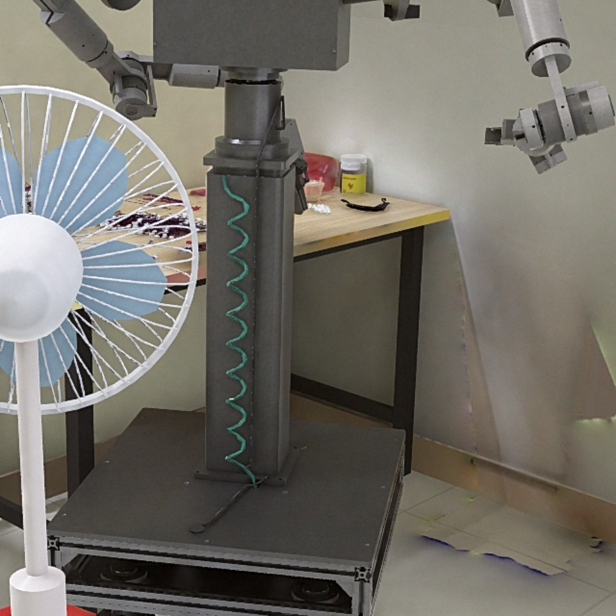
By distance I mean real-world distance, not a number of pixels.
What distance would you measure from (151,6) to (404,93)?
68.0 centimetres

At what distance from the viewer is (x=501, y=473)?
341.3cm

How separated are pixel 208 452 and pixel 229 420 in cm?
8.1

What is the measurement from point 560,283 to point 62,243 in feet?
6.12

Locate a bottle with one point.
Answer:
(357, 179)

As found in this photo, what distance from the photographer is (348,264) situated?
11.965 feet

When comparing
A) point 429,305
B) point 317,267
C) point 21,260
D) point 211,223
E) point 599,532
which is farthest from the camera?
point 317,267

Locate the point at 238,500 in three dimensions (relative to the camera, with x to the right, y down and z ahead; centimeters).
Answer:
(-12.7, 34.9, 239.4)

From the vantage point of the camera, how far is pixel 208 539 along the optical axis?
88.16 inches

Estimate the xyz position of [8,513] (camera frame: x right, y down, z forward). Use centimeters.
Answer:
(-66.4, 45.5, 292.2)

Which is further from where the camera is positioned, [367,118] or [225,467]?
[367,118]

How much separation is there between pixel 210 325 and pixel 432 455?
1.31 metres

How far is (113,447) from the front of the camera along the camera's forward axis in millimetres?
2617

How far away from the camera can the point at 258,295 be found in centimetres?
237.5

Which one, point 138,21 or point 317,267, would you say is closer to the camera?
point 138,21

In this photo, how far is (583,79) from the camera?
304.8 cm

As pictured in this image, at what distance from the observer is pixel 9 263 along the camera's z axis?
148.4 cm

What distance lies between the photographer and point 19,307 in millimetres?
1491
